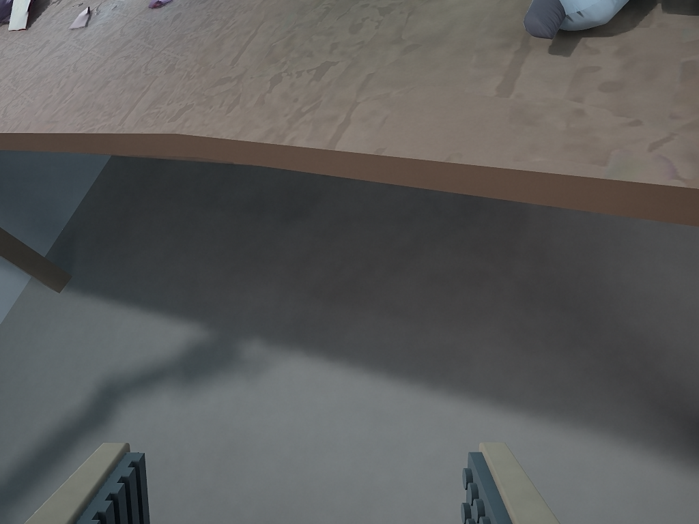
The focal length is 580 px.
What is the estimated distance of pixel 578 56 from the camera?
345 mm

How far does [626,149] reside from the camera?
29.5cm

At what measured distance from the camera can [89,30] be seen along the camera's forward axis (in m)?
0.723

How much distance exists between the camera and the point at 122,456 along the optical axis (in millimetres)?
91

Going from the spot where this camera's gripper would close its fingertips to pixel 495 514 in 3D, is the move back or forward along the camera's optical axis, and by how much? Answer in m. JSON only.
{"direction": "back", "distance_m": 0.021}

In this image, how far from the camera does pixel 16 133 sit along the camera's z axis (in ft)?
2.108

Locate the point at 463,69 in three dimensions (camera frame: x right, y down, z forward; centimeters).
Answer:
(7.5, -12.5, 38.2)

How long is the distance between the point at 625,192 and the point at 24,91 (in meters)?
0.688

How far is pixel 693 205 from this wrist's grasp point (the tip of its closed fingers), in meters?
0.257

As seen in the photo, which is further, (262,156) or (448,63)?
(262,156)

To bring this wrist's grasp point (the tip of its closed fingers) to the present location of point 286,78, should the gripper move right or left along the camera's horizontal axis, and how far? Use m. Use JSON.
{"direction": "left", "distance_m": 0.043}

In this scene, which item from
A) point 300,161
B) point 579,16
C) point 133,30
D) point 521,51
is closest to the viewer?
point 579,16

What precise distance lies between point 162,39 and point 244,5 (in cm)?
10.2

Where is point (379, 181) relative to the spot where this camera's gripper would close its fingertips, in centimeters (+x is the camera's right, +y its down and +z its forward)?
(2.8, -9.4, 30.3)

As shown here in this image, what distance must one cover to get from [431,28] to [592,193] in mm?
189

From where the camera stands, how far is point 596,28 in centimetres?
35.1

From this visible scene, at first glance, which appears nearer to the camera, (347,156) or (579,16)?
(579,16)

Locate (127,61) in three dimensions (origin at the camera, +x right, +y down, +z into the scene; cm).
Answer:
(-23.4, -21.2, 61.9)

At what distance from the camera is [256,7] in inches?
22.10

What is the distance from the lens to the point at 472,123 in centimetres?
35.1

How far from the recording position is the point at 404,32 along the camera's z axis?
434 mm

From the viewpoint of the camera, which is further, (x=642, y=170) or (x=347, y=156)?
(x=347, y=156)

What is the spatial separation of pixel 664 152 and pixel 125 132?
17.31 inches

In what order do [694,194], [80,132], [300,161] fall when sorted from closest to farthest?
1. [694,194]
2. [300,161]
3. [80,132]

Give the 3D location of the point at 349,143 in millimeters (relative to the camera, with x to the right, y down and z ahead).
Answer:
(0, -79, 390)

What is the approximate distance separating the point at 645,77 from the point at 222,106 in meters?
0.317

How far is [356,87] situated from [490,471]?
0.370 meters
